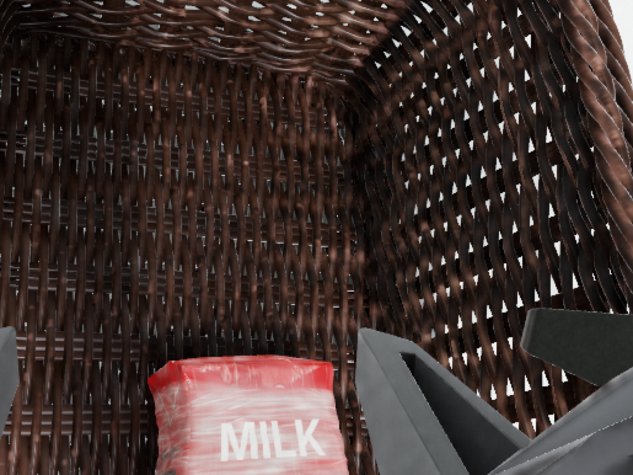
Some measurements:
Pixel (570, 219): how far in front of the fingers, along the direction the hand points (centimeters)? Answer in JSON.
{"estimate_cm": 10.2}

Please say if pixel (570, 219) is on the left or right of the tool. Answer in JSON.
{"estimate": "right"}

